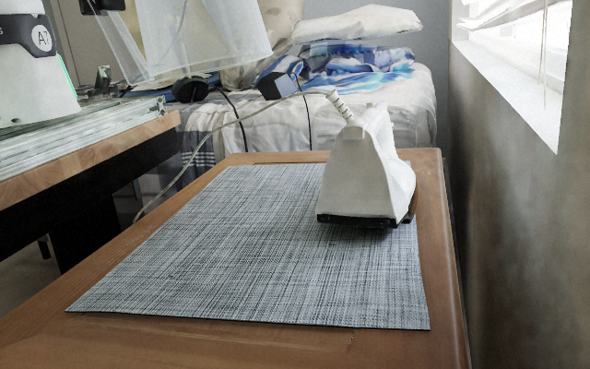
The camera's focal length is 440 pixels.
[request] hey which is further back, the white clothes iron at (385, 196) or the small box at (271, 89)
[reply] The small box
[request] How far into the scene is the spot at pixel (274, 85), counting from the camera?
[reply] Around 133.8 cm
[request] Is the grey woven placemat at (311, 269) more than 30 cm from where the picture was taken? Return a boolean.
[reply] True
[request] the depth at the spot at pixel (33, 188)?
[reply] Around 55.7 cm
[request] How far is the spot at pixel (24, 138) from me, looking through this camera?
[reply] Around 55.5 cm
